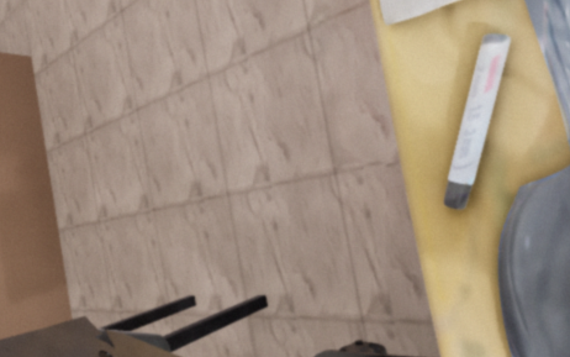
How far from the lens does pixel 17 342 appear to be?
0.208 ft

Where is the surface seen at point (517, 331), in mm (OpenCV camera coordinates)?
(155, 104, 327)

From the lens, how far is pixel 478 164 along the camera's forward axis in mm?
339

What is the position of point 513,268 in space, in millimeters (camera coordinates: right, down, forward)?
(150, 61, 321)

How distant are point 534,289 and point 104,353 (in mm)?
299

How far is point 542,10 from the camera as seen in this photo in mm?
315

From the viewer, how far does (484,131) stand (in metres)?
0.332

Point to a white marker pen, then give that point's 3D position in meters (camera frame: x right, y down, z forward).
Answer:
[490, 67], at (0.135, -0.075, 0.323)

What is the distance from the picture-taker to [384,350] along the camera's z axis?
1173mm

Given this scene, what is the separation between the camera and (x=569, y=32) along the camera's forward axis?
304mm

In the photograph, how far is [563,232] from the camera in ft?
0.963

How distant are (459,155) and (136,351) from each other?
0.295 meters

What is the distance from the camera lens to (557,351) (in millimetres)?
302
